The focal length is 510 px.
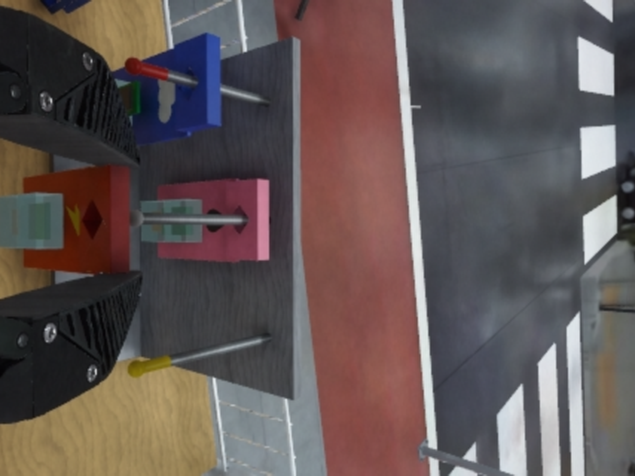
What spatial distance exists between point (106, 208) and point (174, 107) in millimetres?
81

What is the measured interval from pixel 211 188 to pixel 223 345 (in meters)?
0.088

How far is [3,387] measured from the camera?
0.360ft

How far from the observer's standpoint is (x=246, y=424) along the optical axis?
1.703m

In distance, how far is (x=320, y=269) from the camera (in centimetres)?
200.2

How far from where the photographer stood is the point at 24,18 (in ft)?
0.382

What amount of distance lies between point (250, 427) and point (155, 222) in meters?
1.648

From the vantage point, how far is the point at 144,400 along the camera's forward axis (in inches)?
14.09

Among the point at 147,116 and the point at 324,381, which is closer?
the point at 147,116

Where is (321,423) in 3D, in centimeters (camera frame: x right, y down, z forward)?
(1.7, 73.7, 202.0)

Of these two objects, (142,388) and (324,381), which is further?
(324,381)

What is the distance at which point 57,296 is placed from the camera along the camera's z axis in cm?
14.8

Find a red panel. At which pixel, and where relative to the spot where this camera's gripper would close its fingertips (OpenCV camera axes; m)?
(76, 231), offset (-0.028, 0.004, 0.013)

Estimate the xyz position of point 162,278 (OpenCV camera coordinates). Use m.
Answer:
(-0.100, 0.027, 0.329)

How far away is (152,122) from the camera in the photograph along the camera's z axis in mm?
260

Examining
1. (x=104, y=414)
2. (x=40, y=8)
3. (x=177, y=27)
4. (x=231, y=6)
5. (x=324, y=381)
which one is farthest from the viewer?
(x=324, y=381)

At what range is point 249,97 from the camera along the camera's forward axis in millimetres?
253

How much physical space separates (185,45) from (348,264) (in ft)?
6.354
